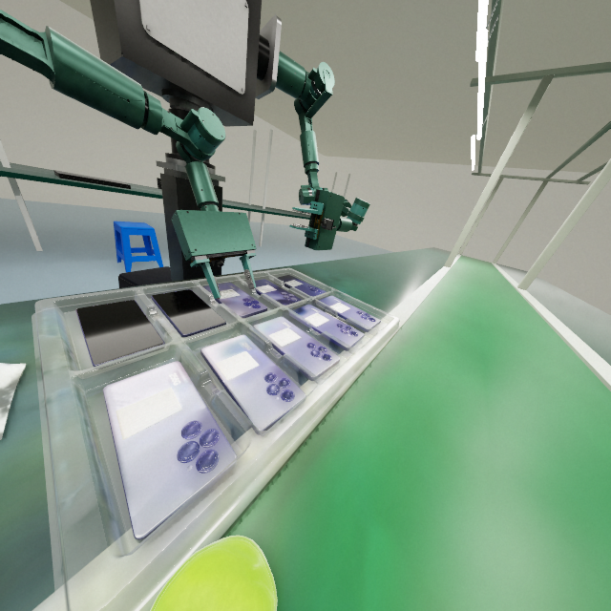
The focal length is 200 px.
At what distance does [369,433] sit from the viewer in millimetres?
265

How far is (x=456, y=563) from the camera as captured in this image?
175mm

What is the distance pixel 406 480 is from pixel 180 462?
0.778ft

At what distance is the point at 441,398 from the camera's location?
349 millimetres

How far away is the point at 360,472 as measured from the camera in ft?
0.73

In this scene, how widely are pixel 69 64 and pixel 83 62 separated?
0.02 meters

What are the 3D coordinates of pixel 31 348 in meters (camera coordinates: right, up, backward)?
(-0.365, -0.058, -0.265)

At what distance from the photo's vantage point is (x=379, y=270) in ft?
3.65

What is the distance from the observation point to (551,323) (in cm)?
87.2

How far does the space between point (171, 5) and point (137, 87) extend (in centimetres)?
32.2

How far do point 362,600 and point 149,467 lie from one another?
197 mm

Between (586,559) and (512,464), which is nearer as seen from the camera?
(586,559)

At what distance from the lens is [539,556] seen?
191mm

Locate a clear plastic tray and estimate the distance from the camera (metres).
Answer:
(96, 502), 0.142 metres

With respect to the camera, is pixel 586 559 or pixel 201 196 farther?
pixel 201 196

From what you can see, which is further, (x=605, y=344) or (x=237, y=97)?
(x=605, y=344)

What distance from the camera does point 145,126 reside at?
0.33 meters

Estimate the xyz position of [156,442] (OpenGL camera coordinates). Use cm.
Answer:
(-14.3, -13.1, -19.1)
